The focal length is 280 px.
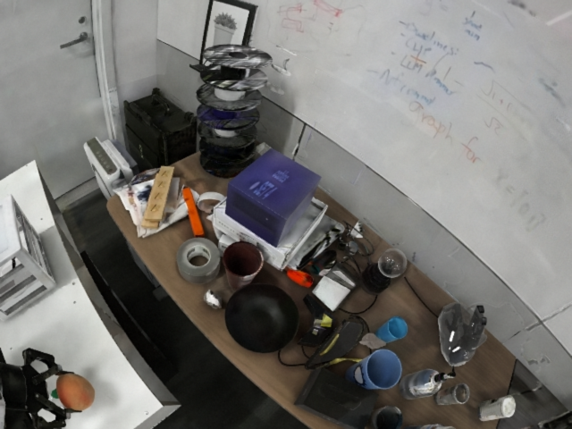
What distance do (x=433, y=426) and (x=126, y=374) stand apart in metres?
0.685

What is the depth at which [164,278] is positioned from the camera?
669mm

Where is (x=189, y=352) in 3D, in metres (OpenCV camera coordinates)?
(-0.484, 0.689, 1.213)

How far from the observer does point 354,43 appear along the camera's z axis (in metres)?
0.656

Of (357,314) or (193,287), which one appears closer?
(193,287)

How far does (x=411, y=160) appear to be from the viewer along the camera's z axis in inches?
28.85

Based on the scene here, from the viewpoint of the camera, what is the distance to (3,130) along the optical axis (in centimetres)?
88.6

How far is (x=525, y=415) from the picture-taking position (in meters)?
0.556

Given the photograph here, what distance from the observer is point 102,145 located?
128.0 centimetres

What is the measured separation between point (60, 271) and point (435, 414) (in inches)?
42.15

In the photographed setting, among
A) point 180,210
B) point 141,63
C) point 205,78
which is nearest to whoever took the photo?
point 205,78

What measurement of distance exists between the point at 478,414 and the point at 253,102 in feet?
3.956

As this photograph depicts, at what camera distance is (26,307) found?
43.3cm

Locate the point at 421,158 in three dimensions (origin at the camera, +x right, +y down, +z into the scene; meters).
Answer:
(0.381, -0.157, 0.709)

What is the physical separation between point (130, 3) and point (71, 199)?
1334 millimetres

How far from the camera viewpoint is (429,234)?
80.7 centimetres

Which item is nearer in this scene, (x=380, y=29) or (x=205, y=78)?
(x=380, y=29)
